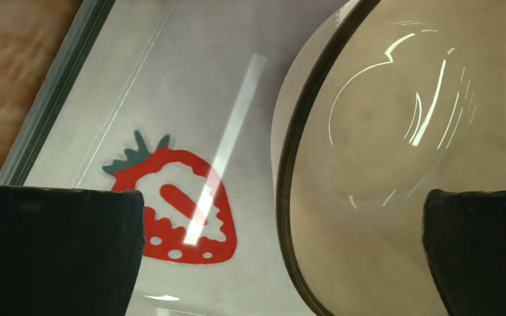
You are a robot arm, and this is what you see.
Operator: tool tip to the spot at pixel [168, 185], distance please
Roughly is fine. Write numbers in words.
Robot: Eight centimetres
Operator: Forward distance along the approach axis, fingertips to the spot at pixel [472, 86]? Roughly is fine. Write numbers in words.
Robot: Nine centimetres
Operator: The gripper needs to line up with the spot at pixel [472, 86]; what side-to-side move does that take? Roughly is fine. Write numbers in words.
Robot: Right by eight centimetres
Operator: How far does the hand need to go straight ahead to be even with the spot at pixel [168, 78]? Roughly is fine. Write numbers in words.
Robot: Six centimetres
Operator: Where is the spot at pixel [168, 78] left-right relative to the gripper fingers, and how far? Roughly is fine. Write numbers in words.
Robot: Left by four centimetres
